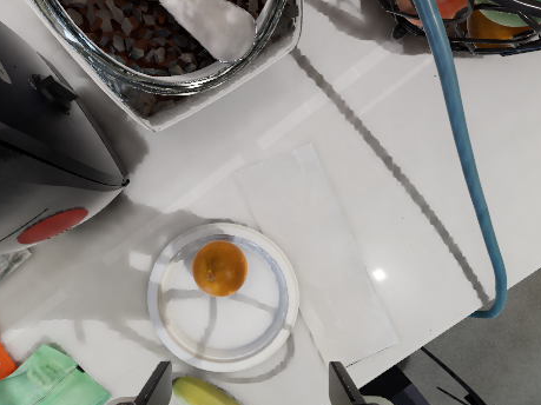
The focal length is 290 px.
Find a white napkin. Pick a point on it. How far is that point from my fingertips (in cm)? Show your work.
Where the fingertips would meet: pixel (250, 366), depth ≈ 16.9 cm
White napkin: pixel (276, 184), depth ≈ 28.3 cm
Forward = object depth - fingertip depth = 28.3 - 16.9 = 11.4 cm
Right of the fingertips ≈ 2.5 cm
Down from the fingertips ≈ -12.8 cm
Distance = sqrt(forward^2 + right^2 + down^2) = sqrt(11.4^2 + 2.5^2 + (-12.8)^2) = 17.3 cm
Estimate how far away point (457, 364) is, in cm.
120.8
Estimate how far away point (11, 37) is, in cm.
20.5
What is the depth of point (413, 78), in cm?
27.3
